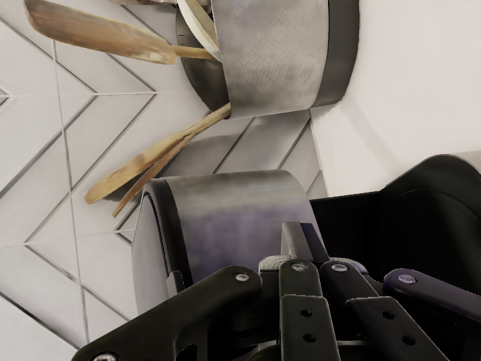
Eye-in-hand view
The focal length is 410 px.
the wooden spatula seen at <42, 19> or the point at <95, 55> nearest fingertips = the wooden spatula seen at <42, 19>
the point at <195, 39> alignment move from the gripper axis = left: 69 mm and up: 94 mm
left or right from the fingertips to the wooden spoon seen at <155, 168> = left
the wooden spoon seen at <155, 168> forward distance from tips along the approach axis = 204 mm
